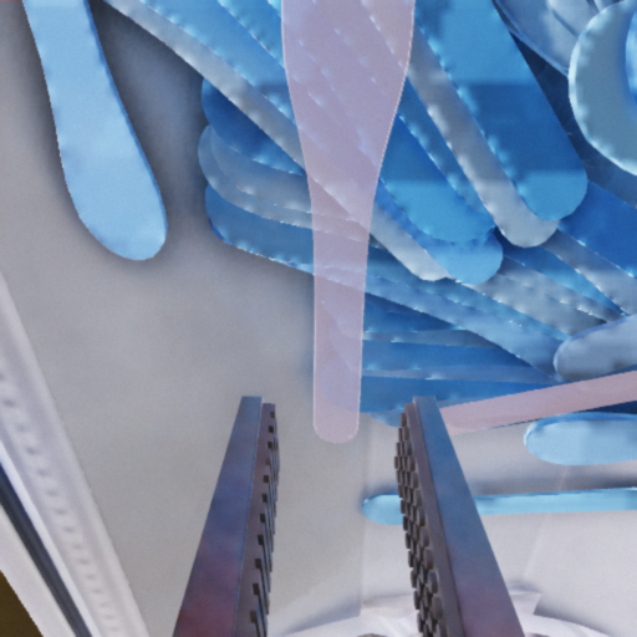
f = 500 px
Compute the depth of the pink spatula at pixel (355, 39) in camera coordinates. Answer in centimeters.
=> Around 8.4 centimeters.
Where along the depth axis is the spot at pixel (130, 580), counting from the camera in centimeters?
=> 19.4 centimeters, roughly.
Find the depth of the blue spatula at pixel (112, 151). Answer in centimeters.
=> Around 10.4 centimeters.
Checking: how far is the blue spatula at pixel (112, 151) from the spot at pixel (393, 306) in centimeters?
=> 8.5 centimeters or so.
Of the spot at pixel (14, 342) and the spot at pixel (125, 163), which is a longer way from the camera?
=> The spot at pixel (14, 342), I'd say.
Range to the spot at pixel (217, 372) in centimeters?
=> 16.0 centimeters from the camera.
